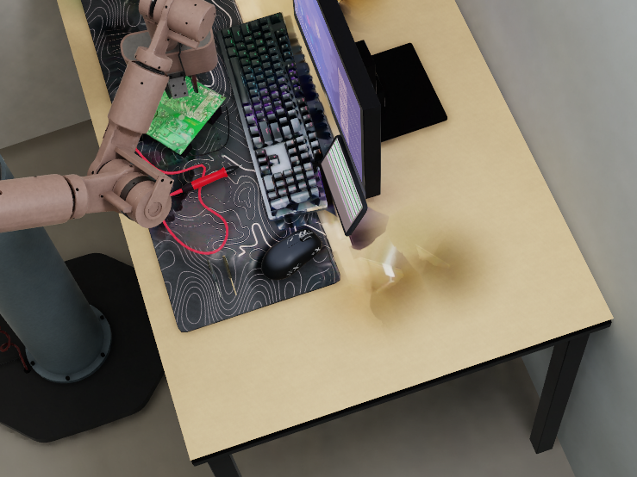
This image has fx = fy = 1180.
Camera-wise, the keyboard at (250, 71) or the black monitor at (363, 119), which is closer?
the black monitor
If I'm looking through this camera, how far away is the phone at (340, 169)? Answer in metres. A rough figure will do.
approximately 2.1 metres
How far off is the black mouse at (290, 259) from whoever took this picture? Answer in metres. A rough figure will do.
approximately 2.0 metres
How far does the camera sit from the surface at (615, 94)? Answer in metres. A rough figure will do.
approximately 1.7 metres
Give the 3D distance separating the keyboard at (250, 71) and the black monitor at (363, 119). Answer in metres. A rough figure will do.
approximately 0.5 metres
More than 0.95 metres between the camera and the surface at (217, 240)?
yes
